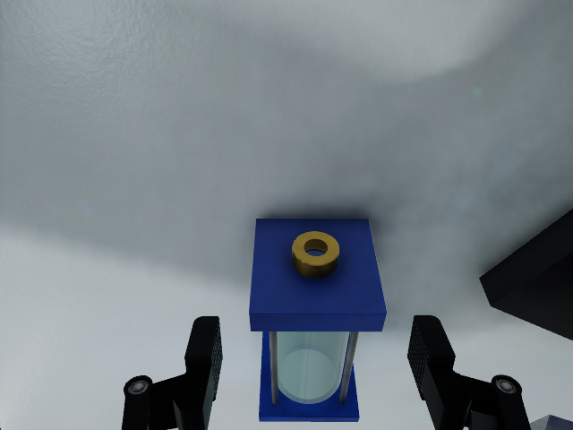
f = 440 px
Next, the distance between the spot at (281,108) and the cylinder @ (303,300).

0.065 metres

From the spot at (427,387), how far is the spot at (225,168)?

0.100 metres

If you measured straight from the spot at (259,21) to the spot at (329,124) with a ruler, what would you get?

0.041 metres

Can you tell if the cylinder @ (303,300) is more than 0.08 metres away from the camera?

yes

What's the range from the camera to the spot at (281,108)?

0.148 metres

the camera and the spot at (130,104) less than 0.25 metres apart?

yes

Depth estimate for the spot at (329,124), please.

0.152 metres

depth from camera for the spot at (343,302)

0.150 metres

